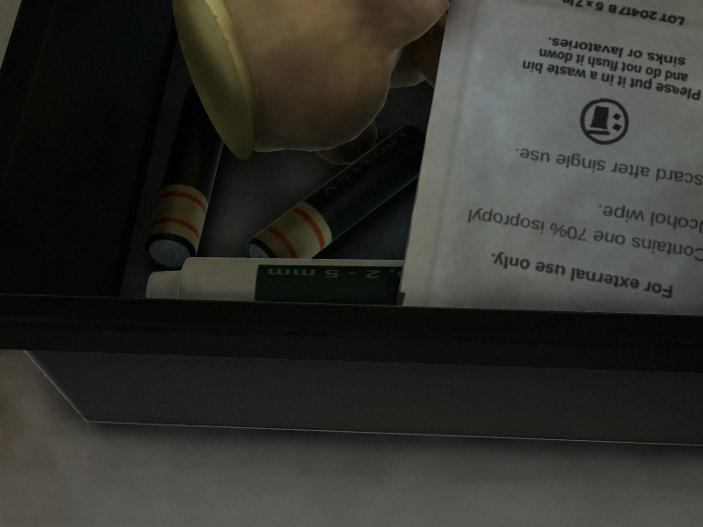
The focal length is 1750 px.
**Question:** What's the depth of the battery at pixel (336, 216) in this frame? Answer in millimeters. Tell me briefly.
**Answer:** 343 mm from the camera.

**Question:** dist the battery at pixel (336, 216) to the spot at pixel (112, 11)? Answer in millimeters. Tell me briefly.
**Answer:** Looks like 65 mm.

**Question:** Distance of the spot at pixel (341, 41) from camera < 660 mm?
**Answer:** Yep.

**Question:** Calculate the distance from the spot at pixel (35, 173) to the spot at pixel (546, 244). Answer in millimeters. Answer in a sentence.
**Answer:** I'd say 93 mm.

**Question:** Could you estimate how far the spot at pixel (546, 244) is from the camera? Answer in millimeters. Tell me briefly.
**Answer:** About 313 mm from the camera.

